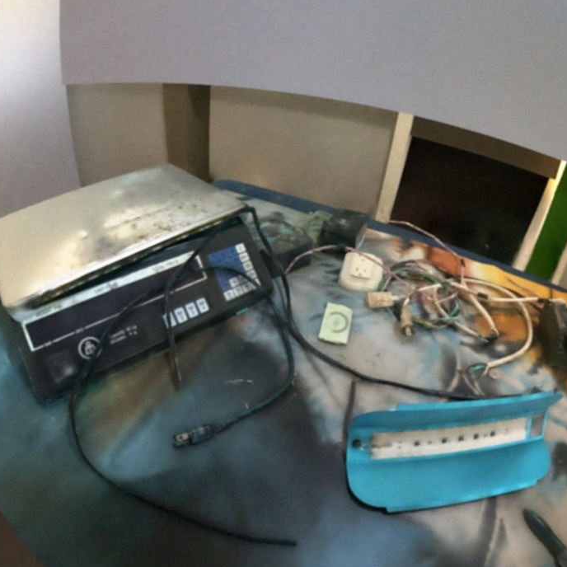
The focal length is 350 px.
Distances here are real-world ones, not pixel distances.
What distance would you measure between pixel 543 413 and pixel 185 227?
1.542ft

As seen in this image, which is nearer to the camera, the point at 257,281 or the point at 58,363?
the point at 58,363

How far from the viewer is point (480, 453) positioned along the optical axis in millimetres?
285

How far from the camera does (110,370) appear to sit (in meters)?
0.34

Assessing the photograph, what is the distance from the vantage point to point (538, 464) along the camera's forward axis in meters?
0.26

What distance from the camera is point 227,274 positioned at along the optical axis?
437 mm

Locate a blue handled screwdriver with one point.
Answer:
(537, 525)

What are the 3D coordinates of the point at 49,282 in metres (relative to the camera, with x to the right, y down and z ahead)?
(-0.247, 0.005, 0.307)

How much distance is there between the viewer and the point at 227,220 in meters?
0.36

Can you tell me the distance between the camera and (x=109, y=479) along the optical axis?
259mm

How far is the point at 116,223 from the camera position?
1.304ft

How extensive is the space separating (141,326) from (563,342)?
52.8 cm

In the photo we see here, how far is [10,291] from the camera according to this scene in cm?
28.8

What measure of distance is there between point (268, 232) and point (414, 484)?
0.40 meters

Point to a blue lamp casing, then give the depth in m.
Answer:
[496, 441], 0.286 m

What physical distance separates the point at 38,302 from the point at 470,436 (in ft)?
1.50

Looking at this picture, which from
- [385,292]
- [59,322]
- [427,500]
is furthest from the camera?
[385,292]

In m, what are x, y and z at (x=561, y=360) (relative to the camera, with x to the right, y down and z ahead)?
(0.368, 0.116, 0.350)

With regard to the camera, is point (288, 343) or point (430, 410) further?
point (288, 343)
